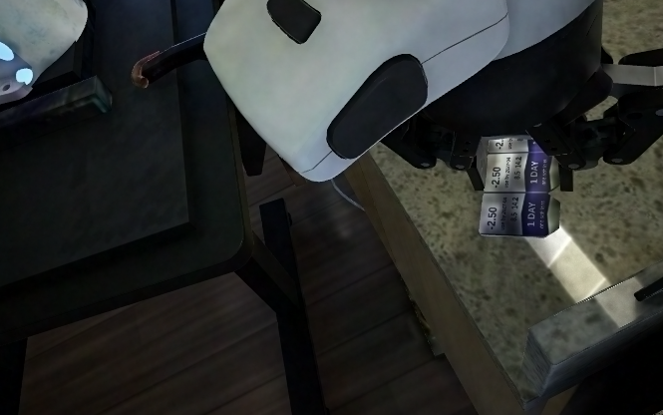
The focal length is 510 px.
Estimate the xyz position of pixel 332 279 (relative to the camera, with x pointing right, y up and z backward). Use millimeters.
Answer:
(3, -185, -1314)

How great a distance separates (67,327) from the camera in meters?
1.452

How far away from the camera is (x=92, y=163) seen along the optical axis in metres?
0.483

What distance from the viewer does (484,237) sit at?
35.5cm

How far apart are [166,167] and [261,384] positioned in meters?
0.893

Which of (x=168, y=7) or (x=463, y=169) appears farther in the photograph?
(x=168, y=7)

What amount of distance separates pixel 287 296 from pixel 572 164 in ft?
2.968

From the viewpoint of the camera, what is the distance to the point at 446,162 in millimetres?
297

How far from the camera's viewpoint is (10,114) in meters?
0.510

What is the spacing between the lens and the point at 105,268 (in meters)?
0.434

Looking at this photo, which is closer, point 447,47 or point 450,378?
point 447,47

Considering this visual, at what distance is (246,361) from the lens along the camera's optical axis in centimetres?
126.2

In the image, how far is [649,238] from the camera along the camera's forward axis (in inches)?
12.81

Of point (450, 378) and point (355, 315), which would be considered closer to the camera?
point (450, 378)

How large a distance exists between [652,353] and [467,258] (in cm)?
14.6

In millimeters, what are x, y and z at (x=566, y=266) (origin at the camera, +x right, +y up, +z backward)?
(152, -38, -330)

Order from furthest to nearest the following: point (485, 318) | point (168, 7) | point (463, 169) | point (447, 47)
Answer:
point (168, 7) > point (485, 318) > point (463, 169) > point (447, 47)

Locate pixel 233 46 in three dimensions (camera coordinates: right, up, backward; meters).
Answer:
(-0.029, 0.048, -0.153)

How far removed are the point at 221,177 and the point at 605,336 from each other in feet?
1.062

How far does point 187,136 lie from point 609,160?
36.5 centimetres

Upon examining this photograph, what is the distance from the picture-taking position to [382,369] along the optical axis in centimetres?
116.8

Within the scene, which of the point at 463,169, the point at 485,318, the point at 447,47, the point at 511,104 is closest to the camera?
the point at 447,47

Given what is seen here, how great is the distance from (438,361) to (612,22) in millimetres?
879
